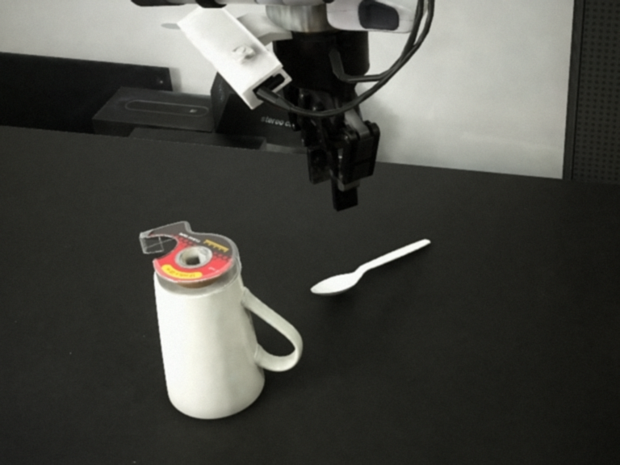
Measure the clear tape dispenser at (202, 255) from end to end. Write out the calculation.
Physical span ≈ 6.8 cm
Edges: (155, 269), (236, 246)
Span in the image = √((236 − 155)² + (269 − 246)²) = 84 px
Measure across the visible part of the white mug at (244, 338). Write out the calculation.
Physical span ≈ 11.4 cm
Edges: (161, 348), (298, 332)
Span in the image = √((298 − 161)² + (348 − 332)²) = 138 px
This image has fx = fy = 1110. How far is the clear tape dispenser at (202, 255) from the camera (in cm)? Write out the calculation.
Distance = focal length × physical span ÷ span in the image = 1110 × 6.8 ÷ 84 = 89.9 cm
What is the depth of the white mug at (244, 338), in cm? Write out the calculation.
Distance = focal length × physical span ÷ span in the image = 1110 × 11.4 ÷ 138 = 91.7 cm
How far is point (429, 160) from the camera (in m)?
1.72
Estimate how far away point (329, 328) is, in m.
1.02
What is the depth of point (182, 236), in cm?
90.9
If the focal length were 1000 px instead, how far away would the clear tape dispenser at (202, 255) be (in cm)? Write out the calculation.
Distance = focal length × physical span ÷ span in the image = 1000 × 6.8 ÷ 84 = 81.0 cm
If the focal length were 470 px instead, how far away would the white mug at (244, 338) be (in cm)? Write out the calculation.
Distance = focal length × physical span ÷ span in the image = 470 × 11.4 ÷ 138 = 38.8 cm
